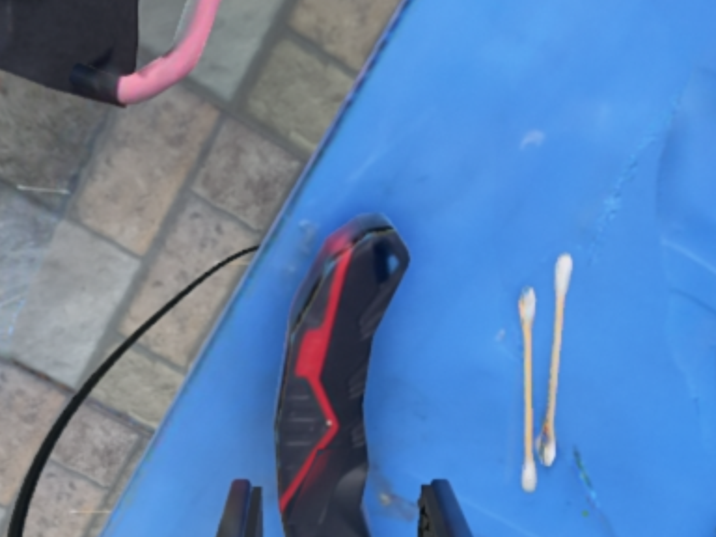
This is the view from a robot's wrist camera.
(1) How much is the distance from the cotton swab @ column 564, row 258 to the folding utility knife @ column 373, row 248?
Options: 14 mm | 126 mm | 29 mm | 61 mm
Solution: 61 mm
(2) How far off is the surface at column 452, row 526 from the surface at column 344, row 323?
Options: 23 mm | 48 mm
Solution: 48 mm
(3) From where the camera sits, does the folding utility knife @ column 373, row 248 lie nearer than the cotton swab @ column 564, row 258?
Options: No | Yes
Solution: Yes
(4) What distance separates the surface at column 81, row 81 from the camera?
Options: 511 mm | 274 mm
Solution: 274 mm
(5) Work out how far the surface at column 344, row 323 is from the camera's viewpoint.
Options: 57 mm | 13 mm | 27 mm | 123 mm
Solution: 123 mm
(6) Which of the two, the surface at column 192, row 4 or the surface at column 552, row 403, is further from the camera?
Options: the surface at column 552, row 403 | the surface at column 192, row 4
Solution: the surface at column 192, row 4
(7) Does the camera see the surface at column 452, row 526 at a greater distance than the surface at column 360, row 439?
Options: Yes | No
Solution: No
